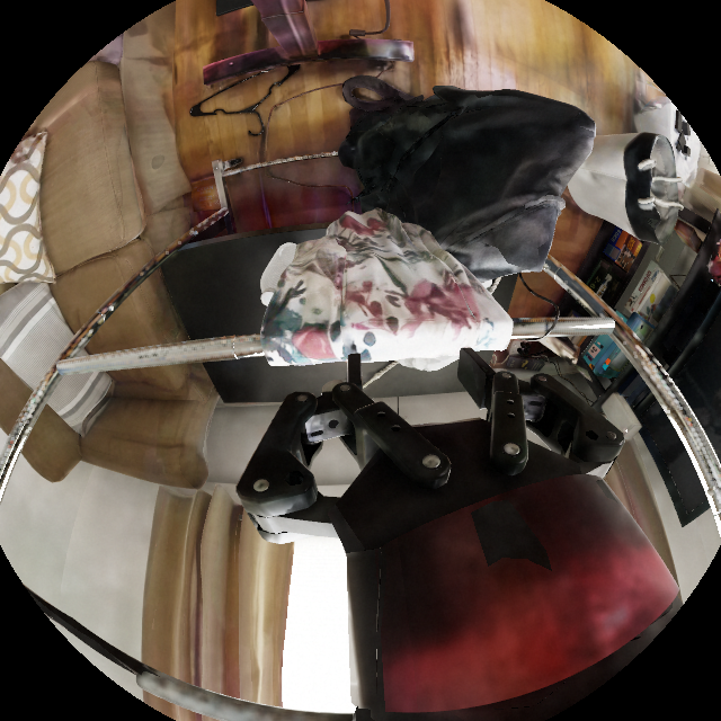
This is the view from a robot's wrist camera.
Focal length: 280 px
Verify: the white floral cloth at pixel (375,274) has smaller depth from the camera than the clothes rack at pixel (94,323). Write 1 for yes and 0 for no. 1
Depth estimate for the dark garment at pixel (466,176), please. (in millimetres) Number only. 351
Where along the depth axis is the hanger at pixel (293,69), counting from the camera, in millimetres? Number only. 524
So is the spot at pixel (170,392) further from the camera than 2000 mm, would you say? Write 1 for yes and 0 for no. 0
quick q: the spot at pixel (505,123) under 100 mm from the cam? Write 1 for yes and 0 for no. 0
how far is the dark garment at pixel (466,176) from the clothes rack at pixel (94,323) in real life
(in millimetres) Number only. 622
